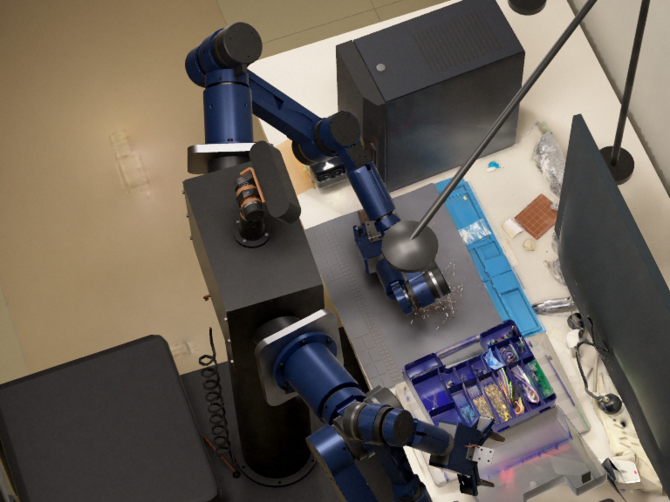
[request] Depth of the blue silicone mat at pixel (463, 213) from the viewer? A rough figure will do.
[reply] 4.3 metres.
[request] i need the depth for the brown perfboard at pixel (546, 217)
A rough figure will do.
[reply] 4.3 metres.
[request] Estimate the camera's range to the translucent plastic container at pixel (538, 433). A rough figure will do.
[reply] 4.0 metres.
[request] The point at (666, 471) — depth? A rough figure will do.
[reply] 3.9 metres.
